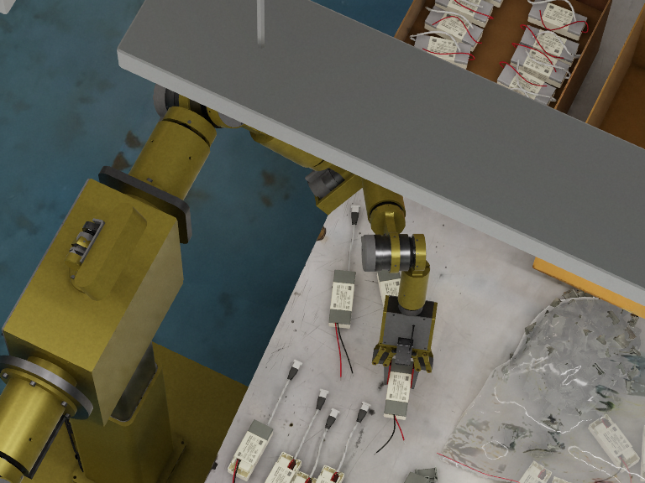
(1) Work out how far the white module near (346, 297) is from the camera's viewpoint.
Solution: 4.40 m
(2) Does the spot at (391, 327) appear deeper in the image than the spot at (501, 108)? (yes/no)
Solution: yes
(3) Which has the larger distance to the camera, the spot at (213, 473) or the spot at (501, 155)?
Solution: the spot at (213, 473)
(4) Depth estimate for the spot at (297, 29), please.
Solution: 2.43 m
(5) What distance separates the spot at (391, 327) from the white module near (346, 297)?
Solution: 0.27 m
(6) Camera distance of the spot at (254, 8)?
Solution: 2.43 m
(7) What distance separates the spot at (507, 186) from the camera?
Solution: 2.37 m
